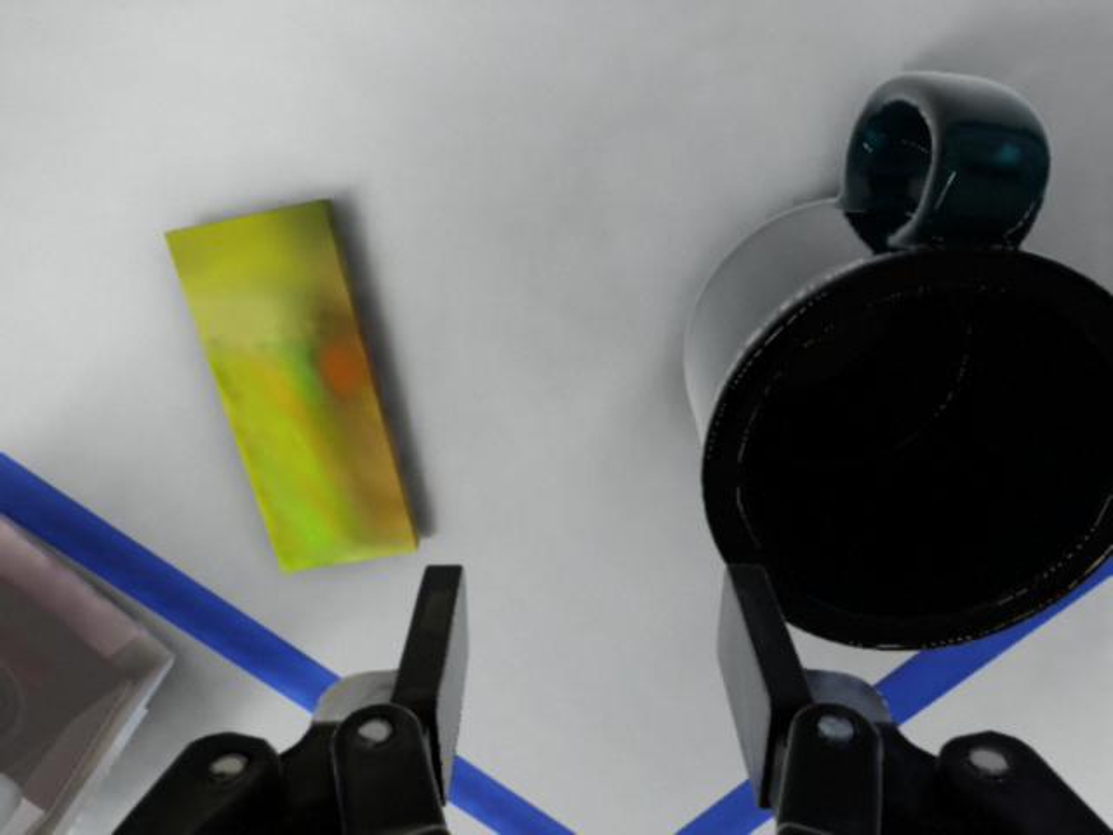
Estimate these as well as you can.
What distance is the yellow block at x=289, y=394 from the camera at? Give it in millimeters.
283

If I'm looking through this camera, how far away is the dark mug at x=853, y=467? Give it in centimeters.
28.5

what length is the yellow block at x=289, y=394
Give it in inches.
4.9

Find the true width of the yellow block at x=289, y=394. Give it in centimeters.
5.2

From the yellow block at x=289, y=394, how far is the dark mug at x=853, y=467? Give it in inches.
7.4

